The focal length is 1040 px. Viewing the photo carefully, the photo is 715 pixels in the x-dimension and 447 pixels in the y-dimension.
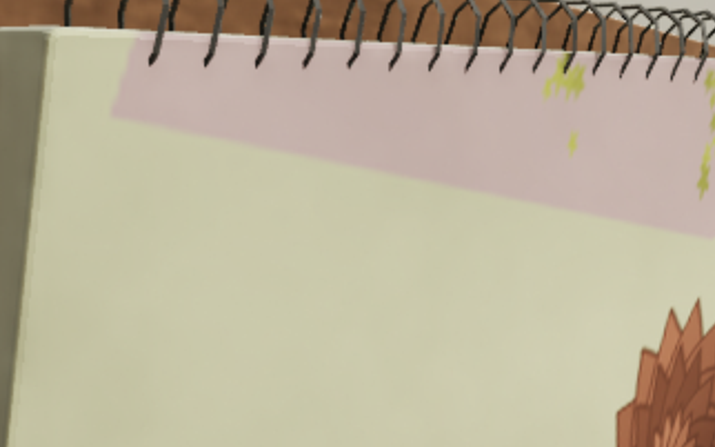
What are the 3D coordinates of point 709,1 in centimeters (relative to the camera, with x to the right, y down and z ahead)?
(39.9, -25.1, 120.8)

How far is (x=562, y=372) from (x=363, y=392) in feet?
0.155

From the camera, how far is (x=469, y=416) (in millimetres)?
170

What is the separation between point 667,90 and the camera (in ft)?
0.631

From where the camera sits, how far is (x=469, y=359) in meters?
0.168

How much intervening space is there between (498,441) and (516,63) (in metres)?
0.063

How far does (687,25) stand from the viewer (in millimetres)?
1228

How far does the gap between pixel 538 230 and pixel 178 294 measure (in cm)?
6.9

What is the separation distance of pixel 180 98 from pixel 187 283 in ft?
0.076

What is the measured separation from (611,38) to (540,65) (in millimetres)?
111

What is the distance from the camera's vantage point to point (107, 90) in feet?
0.394

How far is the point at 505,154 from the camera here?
0.166m

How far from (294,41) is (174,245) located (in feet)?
0.103

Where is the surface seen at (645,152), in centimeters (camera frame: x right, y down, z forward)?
(5.2, -1.3, 19.1)

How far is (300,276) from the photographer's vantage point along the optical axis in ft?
0.469

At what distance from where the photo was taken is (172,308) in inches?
5.12

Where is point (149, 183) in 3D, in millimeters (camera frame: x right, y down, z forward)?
(-25, -5, 125)

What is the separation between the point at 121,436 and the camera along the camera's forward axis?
0.128 m
